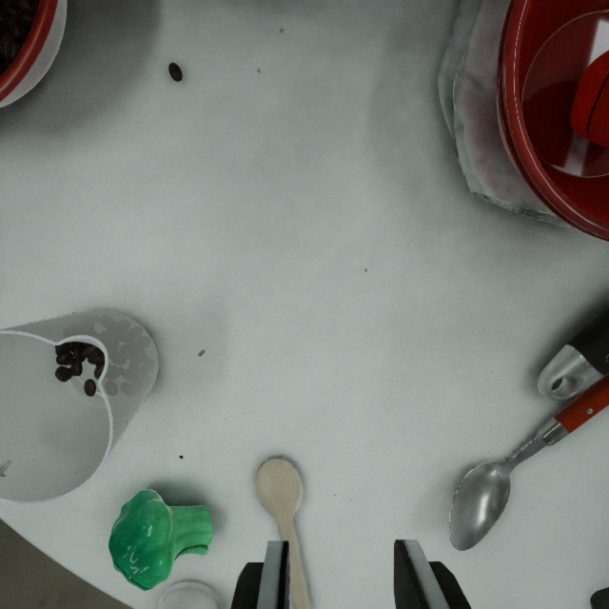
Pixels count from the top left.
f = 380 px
Sideways distance, fingertips to the wooden spoon at <279, 479> in cm? Answer in JSON. Count left as positive.

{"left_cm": 2.9}

How far is the red bowl at <39, 63> from the end of the gripper fingers in cm? Answer in JSON.

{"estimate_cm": 25.0}

how do i move the hand so it points straight at the red tomato at <584, 100>, left/right and up/down
Report lengths in cm. Answer in JSON. Positive means left and down.

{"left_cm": -12.8, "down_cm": -17.6}

How far laterally do the gripper fingers have to travel to be aligned with the metal spoon at <480, 498> in cm? Answer in JSON. Use signs: + is left.

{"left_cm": -11.3}

Is pixel <427, 438> on the gripper's line, within 3.6 cm? Answer in JSON.

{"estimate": false}

Could you say whether pixel <270, 111> or the green broccoli at <146, 528> is closer to the end effector tips? Answer in JSON.

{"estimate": "green broccoli at <146, 528>"}

distance gripper fingertips→pixel <315, 508> in cm? Answer in JSON.

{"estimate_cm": 17.3}

Report the distance the red tomato at <584, 100> lies ahead of the fingertips along the gripper's heading. Report lengths in cm. Answer in JSON.

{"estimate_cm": 8.4}

